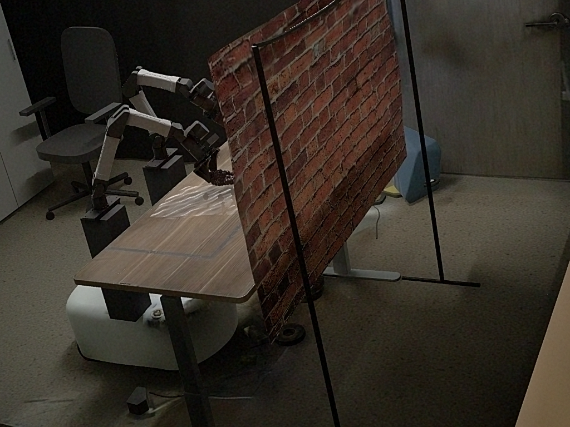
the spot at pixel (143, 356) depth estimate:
4.20m
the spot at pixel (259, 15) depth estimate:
5.53m
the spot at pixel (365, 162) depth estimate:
3.98m
